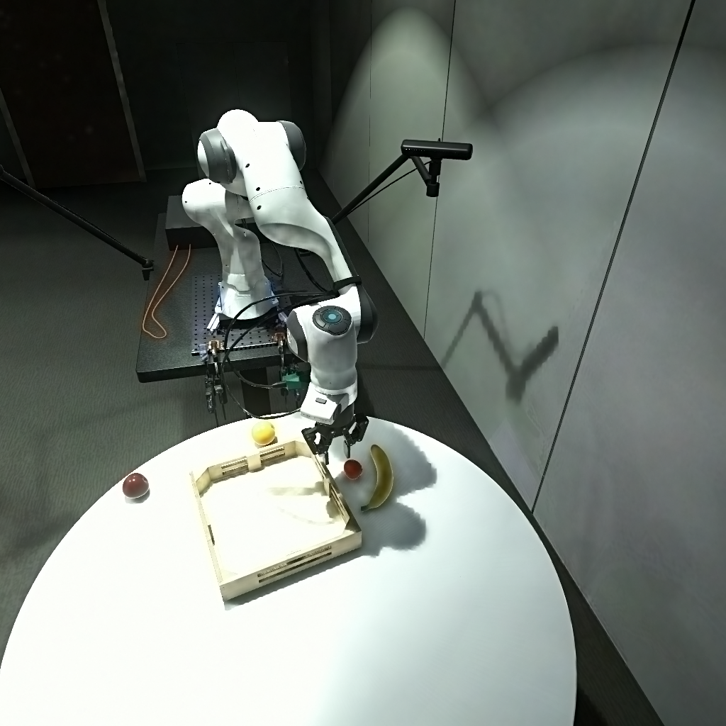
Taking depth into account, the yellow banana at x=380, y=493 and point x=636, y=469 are 75.6 cm apart.
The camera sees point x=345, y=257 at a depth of 101.7 cm.
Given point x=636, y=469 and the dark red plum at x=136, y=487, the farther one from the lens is point x=636, y=469.
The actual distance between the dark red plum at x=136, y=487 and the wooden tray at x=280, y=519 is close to 32.0 cm.
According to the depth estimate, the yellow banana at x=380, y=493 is 113.4 cm from the camera.
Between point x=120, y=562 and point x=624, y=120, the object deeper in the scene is point x=624, y=120.
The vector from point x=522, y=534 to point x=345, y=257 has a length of 67.6 cm.
